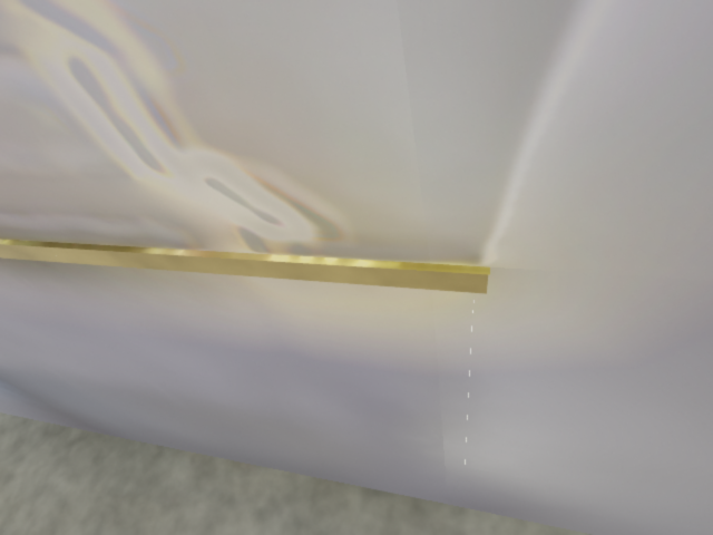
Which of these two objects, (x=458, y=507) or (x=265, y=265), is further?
(x=458, y=507)

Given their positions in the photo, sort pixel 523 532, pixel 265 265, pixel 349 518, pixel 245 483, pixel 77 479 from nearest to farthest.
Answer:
pixel 265 265, pixel 523 532, pixel 349 518, pixel 245 483, pixel 77 479

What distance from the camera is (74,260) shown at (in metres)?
0.39

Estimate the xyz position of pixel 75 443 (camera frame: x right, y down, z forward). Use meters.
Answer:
(-0.703, 0.438, 1.089)

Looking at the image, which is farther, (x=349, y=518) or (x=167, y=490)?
(x=167, y=490)

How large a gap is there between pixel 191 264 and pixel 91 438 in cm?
100.1

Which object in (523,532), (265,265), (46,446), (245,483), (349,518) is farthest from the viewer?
(46,446)

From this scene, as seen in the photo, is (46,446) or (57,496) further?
(46,446)

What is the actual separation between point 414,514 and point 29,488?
2.983ft

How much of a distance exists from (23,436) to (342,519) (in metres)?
0.87

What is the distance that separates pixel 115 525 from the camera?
0.95 m

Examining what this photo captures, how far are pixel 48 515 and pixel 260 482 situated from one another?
0.50 m

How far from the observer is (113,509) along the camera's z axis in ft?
3.18

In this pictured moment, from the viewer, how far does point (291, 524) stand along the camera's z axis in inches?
34.94

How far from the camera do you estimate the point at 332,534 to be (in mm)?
863

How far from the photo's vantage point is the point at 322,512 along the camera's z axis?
0.89m

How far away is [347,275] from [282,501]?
0.79m

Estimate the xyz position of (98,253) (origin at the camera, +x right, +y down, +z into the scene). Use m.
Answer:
(-0.220, -0.012, 0.372)

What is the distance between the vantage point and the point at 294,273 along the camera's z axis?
0.33 meters

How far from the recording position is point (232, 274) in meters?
0.35

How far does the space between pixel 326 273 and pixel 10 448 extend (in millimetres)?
1254

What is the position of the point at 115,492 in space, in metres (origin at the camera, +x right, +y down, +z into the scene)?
(-0.550, 0.512, 0.993)

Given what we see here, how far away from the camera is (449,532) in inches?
32.72
